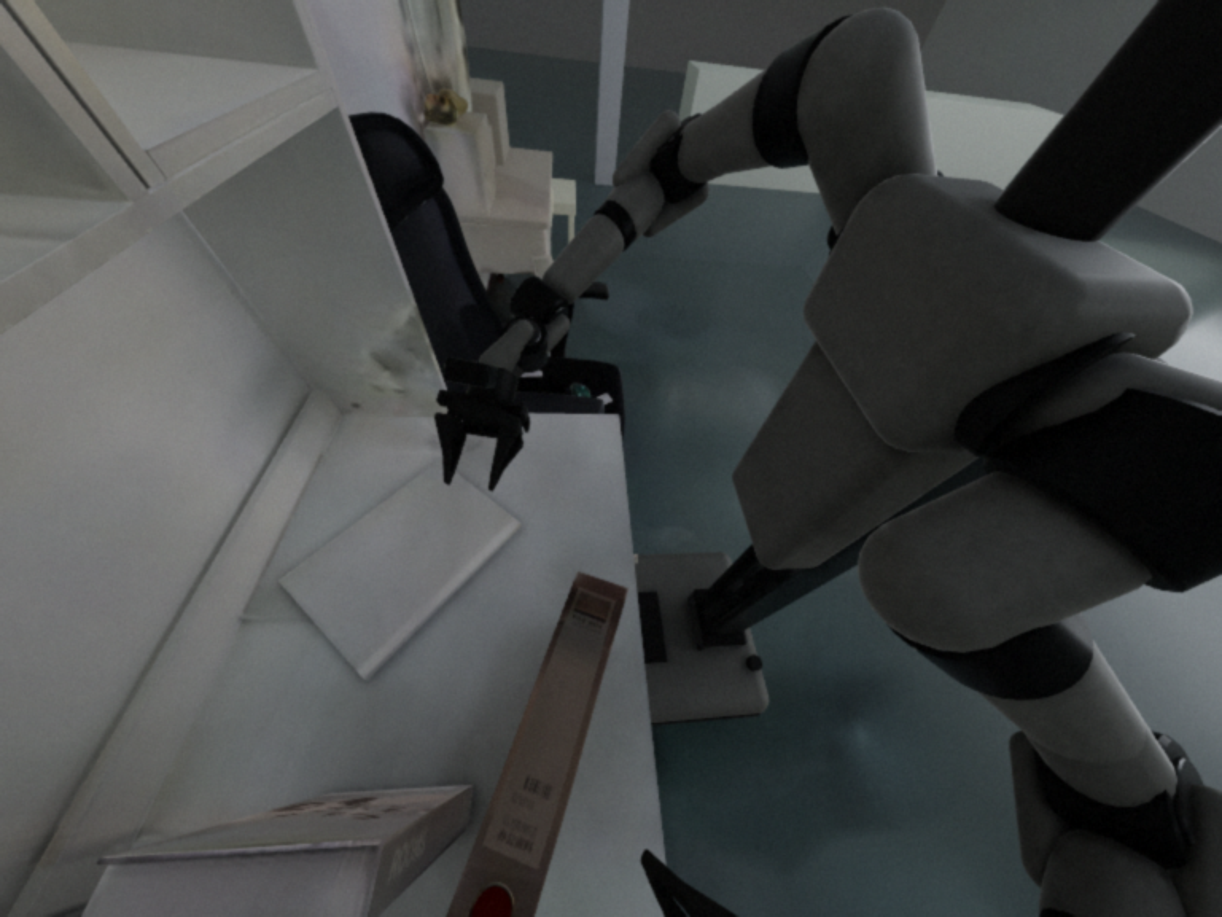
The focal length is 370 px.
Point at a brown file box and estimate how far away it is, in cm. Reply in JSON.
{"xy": [579, 637], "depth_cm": 35.2}
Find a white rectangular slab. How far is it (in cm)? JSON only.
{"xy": [357, 599], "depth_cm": 55.7}
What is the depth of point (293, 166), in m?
0.44
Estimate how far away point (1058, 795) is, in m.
0.29
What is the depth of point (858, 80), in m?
0.26
